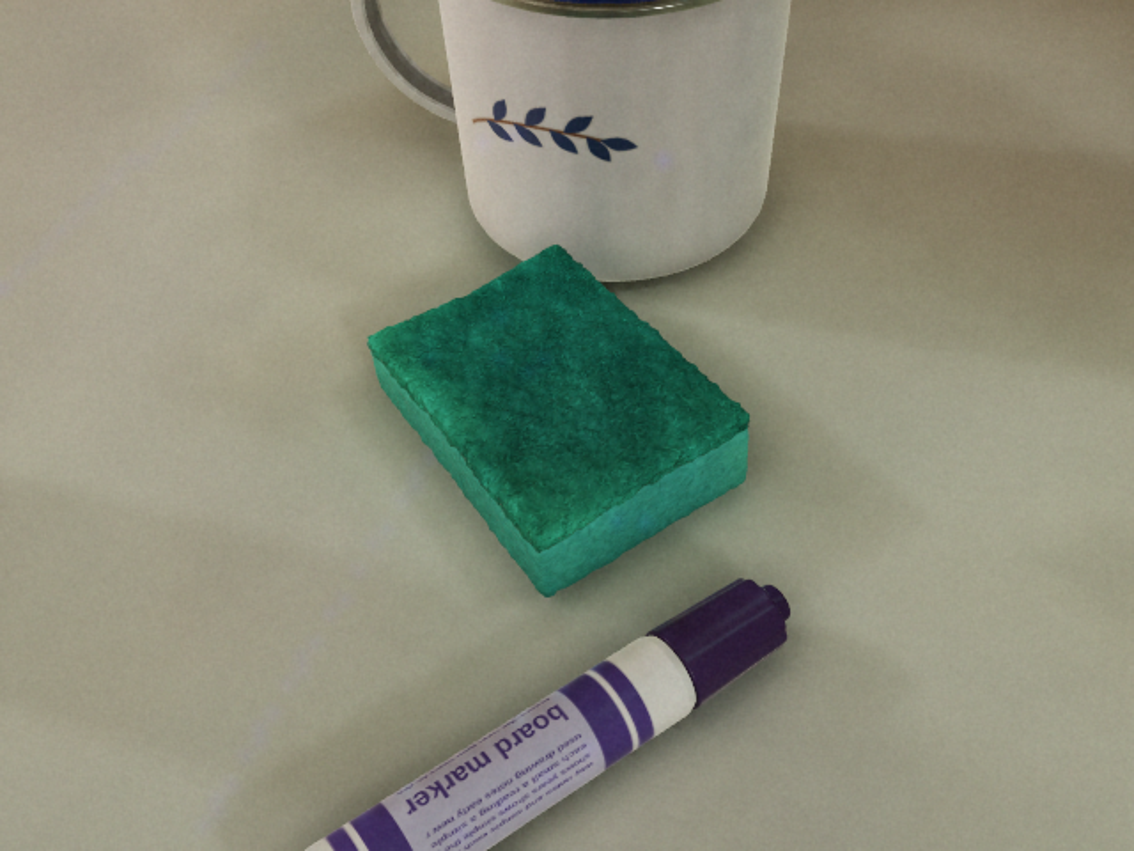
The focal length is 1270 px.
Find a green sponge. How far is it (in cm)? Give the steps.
Location: (567, 431)
Endpoints: (457, 484), (658, 330)
Apparent size = sqrt((658 - 457)**2 + (484 - 330)**2) = 253 px
Real size ~ 6.0 cm
Depth = focal length * real size / apparent size = 1270 * 6.0 / 253 = 30.1 cm
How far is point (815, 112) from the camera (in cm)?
40.4
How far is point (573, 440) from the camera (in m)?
0.283
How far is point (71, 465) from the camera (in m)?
0.314
